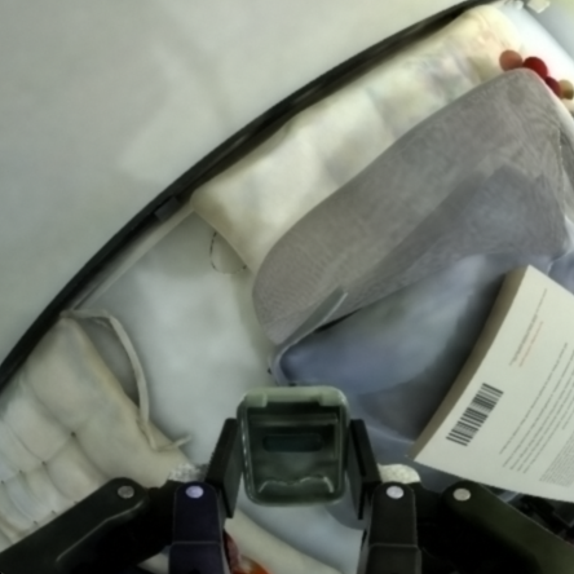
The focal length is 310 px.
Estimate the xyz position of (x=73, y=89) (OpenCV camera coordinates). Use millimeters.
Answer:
(-82, -69, 77)

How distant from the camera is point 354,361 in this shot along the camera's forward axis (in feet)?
0.606

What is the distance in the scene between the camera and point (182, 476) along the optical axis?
0.082 m

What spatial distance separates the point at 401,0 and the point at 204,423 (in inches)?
15.71

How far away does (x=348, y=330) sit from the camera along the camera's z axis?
18.4cm

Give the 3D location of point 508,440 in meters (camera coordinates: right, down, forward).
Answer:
(0.138, 0.105, 0.146)

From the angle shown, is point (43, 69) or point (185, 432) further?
point (185, 432)

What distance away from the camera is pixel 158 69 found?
9.9 centimetres

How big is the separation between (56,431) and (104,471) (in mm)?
59

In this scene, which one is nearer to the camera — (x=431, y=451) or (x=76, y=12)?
(x=76, y=12)

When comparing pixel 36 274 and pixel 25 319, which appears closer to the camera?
pixel 36 274

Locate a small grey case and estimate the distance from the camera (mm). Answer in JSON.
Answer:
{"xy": [274, 458], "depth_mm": 115}

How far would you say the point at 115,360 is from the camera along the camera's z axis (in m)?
0.269

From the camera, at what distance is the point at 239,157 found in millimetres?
240

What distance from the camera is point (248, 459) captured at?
11.0 centimetres

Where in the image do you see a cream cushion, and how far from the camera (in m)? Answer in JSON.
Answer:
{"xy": [57, 427], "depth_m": 0.216}

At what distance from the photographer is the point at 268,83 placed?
163 mm

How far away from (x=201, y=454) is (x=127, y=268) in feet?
0.638

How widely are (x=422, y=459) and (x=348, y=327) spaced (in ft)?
0.322
